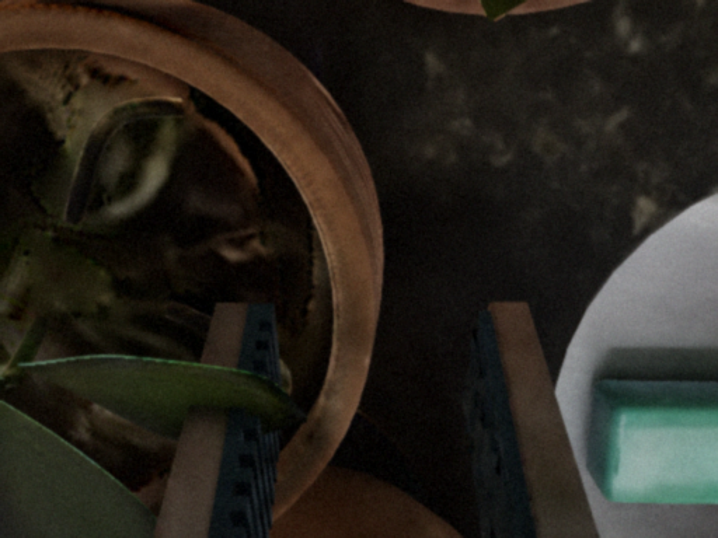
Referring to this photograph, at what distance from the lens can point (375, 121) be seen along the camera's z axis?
0.205 metres

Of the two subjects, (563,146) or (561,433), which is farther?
(563,146)

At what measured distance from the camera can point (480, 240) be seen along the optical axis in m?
0.217

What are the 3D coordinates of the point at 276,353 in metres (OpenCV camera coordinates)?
(-0.013, 0.014, 0.117)

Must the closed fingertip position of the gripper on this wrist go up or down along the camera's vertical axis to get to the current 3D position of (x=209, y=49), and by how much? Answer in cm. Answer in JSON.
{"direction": "up", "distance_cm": 4.7}

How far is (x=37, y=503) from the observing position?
103mm

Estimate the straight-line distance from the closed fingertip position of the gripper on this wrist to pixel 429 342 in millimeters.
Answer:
107

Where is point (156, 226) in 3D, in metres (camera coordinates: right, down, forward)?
(-0.035, -0.007, 0.125)

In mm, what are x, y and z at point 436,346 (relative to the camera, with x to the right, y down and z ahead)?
(24, 24, 226)

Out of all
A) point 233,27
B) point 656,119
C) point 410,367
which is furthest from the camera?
point 410,367

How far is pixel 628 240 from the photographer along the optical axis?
0.218 meters

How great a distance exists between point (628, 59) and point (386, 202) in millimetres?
78

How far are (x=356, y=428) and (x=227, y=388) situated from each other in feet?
0.470

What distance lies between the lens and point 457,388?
23.1cm

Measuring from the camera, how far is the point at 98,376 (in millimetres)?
99

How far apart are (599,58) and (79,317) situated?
0.153m

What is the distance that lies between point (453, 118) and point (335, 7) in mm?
44

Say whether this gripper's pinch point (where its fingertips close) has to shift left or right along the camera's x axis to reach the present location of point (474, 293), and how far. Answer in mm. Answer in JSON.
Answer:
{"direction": "right", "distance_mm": 33}

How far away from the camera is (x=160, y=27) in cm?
10.7

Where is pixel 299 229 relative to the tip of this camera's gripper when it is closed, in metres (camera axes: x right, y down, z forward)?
(-0.013, -0.022, 0.012)

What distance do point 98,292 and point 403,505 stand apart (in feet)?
0.380

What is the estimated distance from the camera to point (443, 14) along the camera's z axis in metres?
0.197

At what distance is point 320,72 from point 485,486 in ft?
0.432

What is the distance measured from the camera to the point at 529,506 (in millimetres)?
87

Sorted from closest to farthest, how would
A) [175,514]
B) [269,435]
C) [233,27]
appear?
[175,514], [269,435], [233,27]

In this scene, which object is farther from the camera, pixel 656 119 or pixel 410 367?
pixel 410 367

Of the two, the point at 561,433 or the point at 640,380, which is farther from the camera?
the point at 640,380
